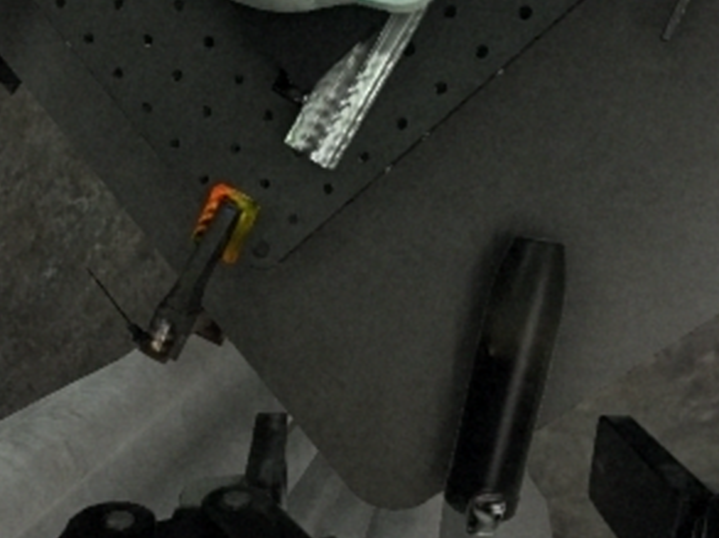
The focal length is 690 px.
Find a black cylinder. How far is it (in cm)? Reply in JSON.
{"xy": [523, 305], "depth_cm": 34.3}
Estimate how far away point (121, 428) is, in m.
0.550
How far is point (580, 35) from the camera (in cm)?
34.5
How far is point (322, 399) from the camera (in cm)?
42.1
